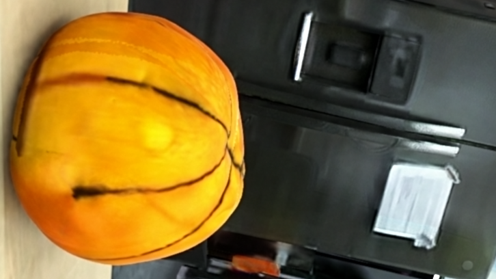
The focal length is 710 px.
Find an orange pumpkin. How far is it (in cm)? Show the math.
Position in the image: (168, 178)
Edges: (127, 12), (127, 263)
Span in pixels = 263 − 12 = 251 px
Actual span ≈ 12.8 cm
Distance from the camera = focal length × actual span ÷ span in pixels = 710 × 12.8 ÷ 251 = 36.2 cm
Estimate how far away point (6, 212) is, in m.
0.37
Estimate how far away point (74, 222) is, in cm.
34.3
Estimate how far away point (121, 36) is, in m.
0.34
